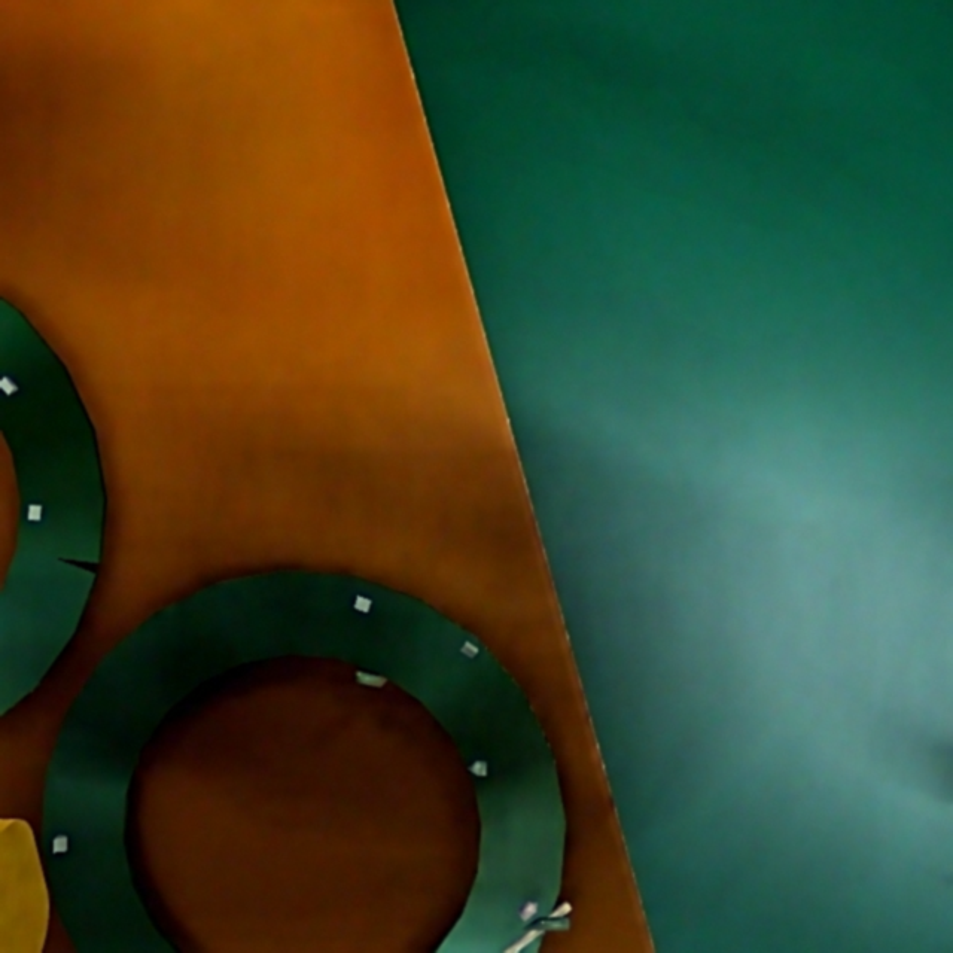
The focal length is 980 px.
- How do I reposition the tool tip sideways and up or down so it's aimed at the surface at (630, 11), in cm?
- Roughly 2.2 cm right and 7.7 cm up.
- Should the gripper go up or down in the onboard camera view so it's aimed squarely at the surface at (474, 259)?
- Head up to aim at the surface at (474, 259).
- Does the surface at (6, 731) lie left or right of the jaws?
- Going by the photo, left.
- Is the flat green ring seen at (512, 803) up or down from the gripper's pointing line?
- It's down.
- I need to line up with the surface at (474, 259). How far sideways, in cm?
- It's 0.7 cm left.
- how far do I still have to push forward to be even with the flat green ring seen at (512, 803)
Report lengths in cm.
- 2.3 cm or so.
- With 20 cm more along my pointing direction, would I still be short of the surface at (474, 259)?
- no
